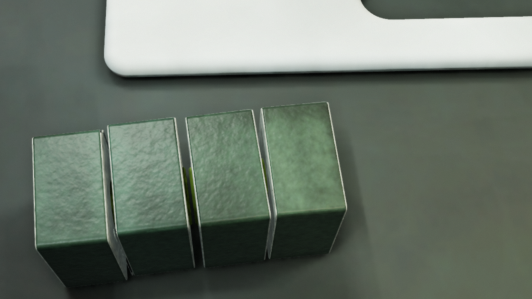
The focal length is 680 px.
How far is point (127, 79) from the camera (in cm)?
25.2
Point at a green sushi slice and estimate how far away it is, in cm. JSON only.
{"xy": [145, 154], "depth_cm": 19.8}
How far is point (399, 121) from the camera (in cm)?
24.5
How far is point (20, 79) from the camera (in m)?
0.252
